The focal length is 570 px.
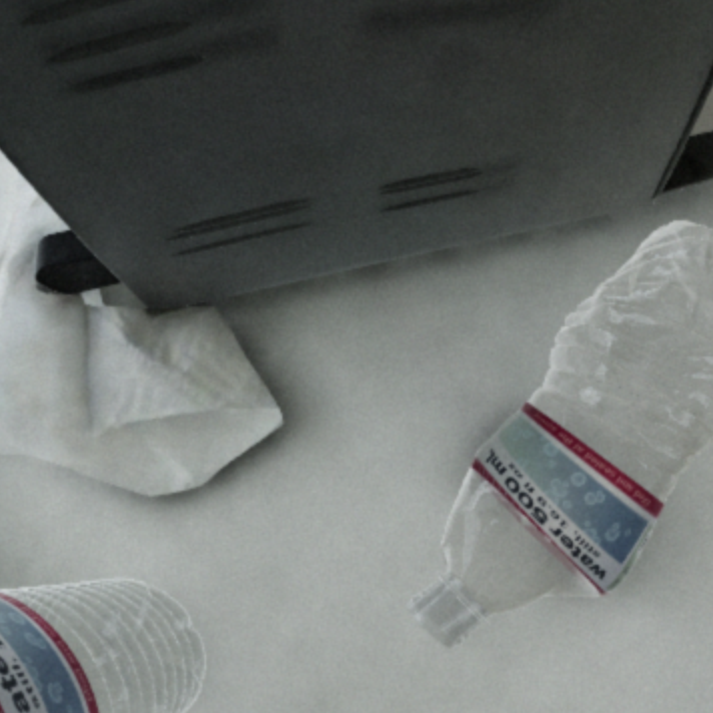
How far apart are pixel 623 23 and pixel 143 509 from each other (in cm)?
24.5

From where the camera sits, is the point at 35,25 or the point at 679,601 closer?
the point at 35,25

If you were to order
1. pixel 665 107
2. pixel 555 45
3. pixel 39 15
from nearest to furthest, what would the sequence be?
pixel 39 15
pixel 555 45
pixel 665 107

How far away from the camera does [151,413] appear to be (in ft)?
0.654

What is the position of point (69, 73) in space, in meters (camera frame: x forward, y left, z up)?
(0.103, 0.064, 0.060)

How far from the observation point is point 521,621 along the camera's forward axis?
0.203m

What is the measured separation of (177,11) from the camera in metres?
0.096

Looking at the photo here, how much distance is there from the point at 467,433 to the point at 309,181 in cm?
12.1

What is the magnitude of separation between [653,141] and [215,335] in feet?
0.605

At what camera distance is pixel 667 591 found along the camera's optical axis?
0.659 feet

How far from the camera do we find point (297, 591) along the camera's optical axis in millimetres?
213

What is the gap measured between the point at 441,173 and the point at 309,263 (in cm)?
6.4

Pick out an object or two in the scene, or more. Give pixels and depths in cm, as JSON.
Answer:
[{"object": "crumpled white paper towel", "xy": [131, 369], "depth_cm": 19.8}]

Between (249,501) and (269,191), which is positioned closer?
(269,191)

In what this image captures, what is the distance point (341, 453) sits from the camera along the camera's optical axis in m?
0.228

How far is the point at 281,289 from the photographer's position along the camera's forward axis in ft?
0.822

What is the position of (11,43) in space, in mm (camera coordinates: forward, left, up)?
(90, 73, 62)

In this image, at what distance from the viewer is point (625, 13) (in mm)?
115
